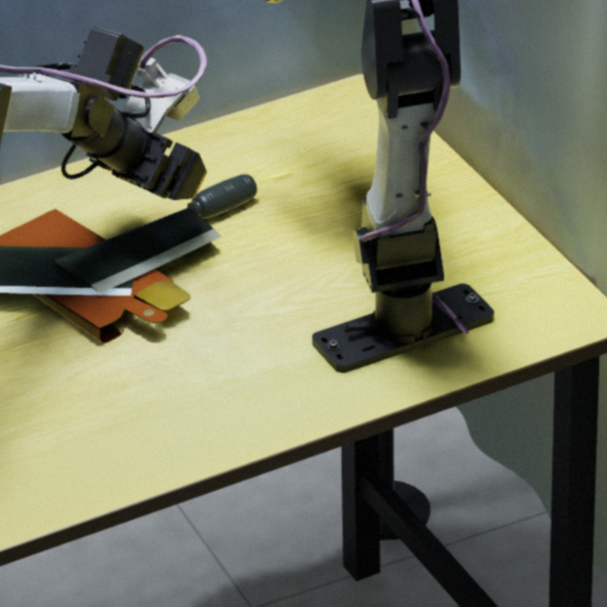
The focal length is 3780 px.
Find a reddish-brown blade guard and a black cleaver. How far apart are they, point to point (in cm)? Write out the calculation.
Reddish-brown blade guard: at (165, 293), depth ~ 420.5 cm
Black cleaver: at (178, 238), depth ~ 429.0 cm
Offset across the image ~ 6.2 cm
Depth offset = 429.0 - 420.5 = 8.5 cm
Total distance = sqrt(offset across the image**2 + depth offset**2) = sqrt(6.2**2 + 8.5**2) = 10.5 cm
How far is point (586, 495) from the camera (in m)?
4.322
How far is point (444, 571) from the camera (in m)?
4.715
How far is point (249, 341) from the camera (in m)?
4.170
